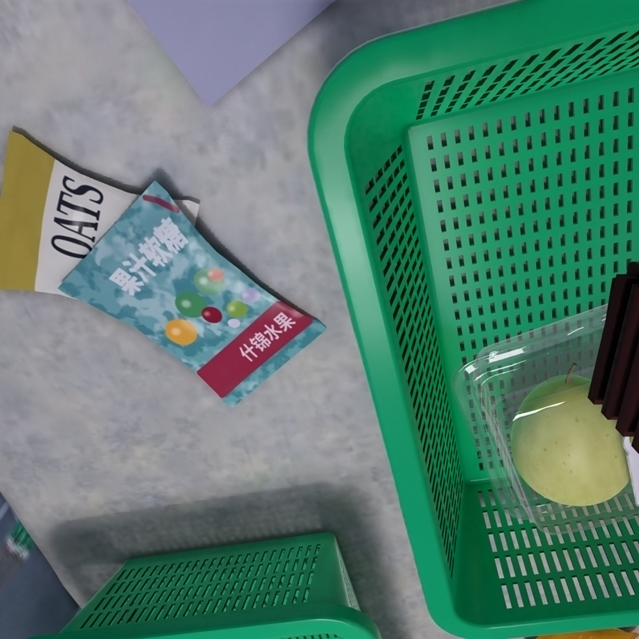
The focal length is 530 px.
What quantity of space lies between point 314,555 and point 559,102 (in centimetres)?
34.2

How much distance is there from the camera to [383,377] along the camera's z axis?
23.4cm

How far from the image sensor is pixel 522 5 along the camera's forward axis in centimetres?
16.6

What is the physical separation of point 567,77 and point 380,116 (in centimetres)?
9.4

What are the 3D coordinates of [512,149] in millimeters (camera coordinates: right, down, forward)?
(101, -89, 275)

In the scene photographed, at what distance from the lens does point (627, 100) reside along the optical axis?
0.262 metres

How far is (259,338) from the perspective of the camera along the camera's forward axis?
0.337m

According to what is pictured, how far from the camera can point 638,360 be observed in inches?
2.70

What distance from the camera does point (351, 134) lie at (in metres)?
0.188

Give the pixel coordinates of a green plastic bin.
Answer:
(437,512)

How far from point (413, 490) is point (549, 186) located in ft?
0.578

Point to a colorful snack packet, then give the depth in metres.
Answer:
[201, 288], 0.313 metres

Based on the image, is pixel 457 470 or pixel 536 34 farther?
pixel 457 470

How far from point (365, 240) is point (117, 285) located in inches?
6.93

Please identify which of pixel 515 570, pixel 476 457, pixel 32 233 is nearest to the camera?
pixel 32 233

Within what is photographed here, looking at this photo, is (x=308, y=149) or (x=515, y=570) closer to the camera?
(x=308, y=149)

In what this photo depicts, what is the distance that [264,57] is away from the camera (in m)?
0.258

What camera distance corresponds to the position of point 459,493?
360 millimetres

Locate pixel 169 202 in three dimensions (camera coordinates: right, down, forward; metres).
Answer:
(-0.082, -0.064, 0.288)
